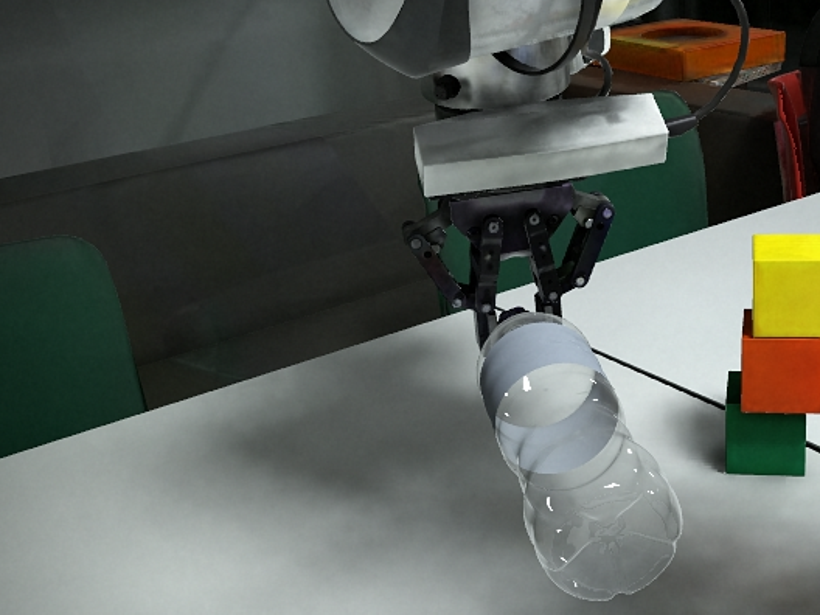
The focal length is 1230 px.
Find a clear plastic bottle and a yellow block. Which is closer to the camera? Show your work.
Clear plastic bottle: pixel (572, 448), depth ≈ 60.6 cm
Yellow block: pixel (794, 260), depth ≈ 71.2 cm
Depths: 60.6 < 71.2
Closer to the camera: clear plastic bottle
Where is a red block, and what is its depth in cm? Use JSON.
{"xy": [792, 382], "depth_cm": 73.9}
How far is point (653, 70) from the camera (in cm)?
247.5
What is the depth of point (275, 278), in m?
2.036
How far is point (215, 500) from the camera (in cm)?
78.4
